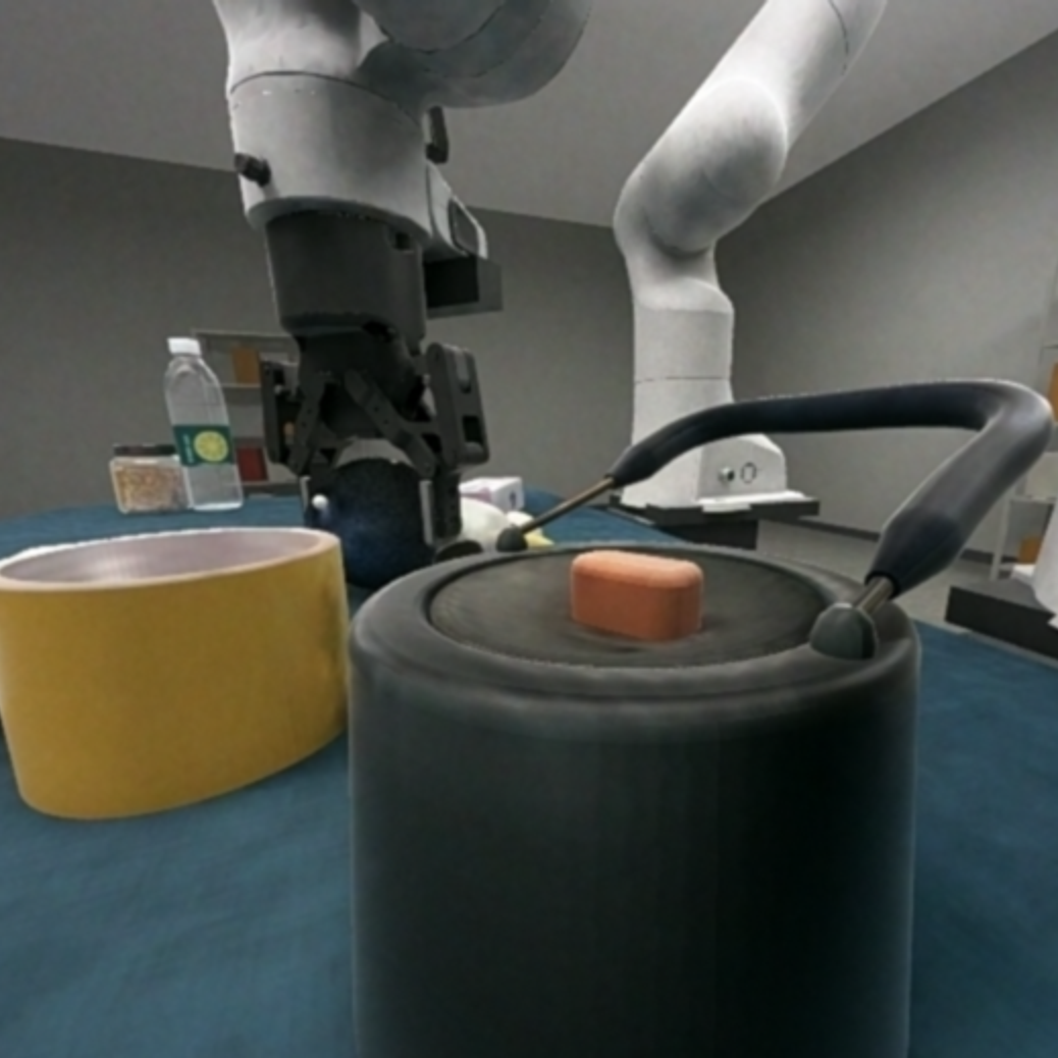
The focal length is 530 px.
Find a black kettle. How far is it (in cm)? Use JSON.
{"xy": [555, 983], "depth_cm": 5.0}
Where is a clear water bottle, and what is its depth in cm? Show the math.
Pixel: (208, 478)
Edge pixels: (185, 352), (217, 509)
Apparent span = √((217 − 185)² + (509 − 352)²) = 160 px
Physical span ≈ 19.9 cm
Depth = focal length × physical span ÷ apparent span = 530 × 19.9 ÷ 160 = 65.9 cm
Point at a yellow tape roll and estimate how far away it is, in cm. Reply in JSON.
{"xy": [237, 665], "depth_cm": 13.9}
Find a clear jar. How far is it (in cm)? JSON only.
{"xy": [164, 482], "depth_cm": 70.1}
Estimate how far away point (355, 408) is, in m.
0.29
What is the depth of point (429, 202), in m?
0.28
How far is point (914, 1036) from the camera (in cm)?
8.3
